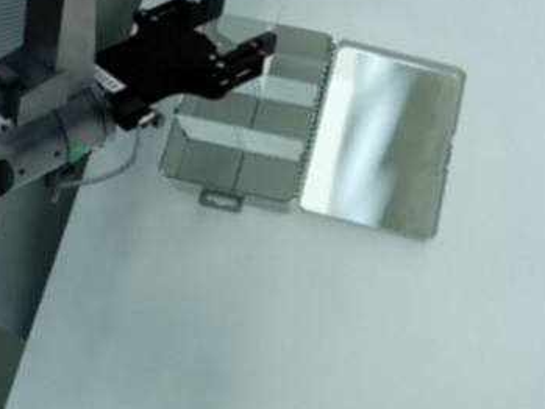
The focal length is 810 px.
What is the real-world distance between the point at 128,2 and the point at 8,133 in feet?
1.289

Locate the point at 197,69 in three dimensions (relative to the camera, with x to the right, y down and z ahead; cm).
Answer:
(-5.2, -9.3, 55.4)

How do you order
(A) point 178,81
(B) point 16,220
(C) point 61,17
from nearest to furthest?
(C) point 61,17, (A) point 178,81, (B) point 16,220

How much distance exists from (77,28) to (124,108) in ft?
0.226

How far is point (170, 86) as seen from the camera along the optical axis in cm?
55.9

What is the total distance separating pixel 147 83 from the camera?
538mm

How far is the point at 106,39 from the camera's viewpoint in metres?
0.815

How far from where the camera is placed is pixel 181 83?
56.2cm

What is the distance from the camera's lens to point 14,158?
0.475 m

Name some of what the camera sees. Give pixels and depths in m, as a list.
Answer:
- grey clear plastic box (397, 145): 0.700 m

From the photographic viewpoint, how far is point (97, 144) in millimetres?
527

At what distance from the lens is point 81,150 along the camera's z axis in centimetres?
51.3

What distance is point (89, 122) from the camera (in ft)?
1.664

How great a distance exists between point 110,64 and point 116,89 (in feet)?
0.091

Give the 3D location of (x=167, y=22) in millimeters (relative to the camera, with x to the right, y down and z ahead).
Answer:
(-76, -132, 585)

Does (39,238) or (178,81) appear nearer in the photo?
(178,81)

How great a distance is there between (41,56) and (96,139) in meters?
0.066

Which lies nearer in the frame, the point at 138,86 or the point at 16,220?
the point at 138,86
